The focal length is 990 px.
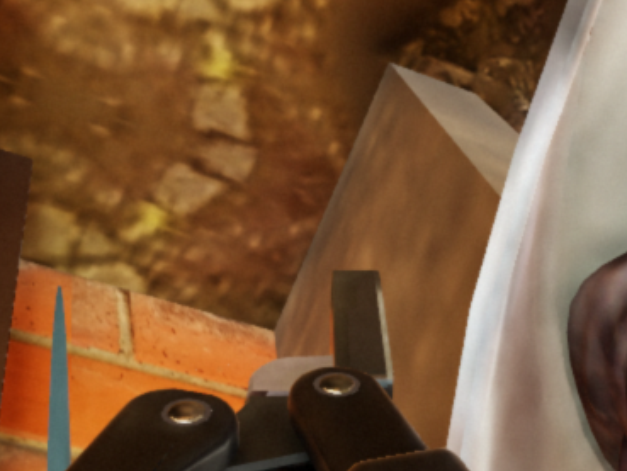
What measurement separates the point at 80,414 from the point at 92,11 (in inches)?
16.68

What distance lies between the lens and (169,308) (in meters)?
1.213

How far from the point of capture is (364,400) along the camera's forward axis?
0.402 ft

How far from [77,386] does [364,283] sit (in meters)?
0.861

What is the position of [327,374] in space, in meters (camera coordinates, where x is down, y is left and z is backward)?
(0.018, -0.002, -0.128)

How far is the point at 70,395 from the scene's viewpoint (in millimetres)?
961

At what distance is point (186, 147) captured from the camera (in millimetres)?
1147

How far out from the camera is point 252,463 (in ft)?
0.394

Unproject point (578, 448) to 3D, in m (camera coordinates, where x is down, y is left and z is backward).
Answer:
(0.055, -0.069, -0.259)

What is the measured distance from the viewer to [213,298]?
1242 mm

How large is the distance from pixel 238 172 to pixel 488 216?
1.689ft

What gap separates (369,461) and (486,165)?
70.6 cm

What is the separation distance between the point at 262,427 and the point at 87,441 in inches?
32.35

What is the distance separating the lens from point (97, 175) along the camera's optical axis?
3.738 feet

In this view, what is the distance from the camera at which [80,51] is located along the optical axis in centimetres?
107.3

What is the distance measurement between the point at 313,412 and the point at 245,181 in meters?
1.069

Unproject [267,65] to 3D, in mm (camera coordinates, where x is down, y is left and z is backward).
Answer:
(-195, 53, -1126)

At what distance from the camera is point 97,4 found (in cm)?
105.5
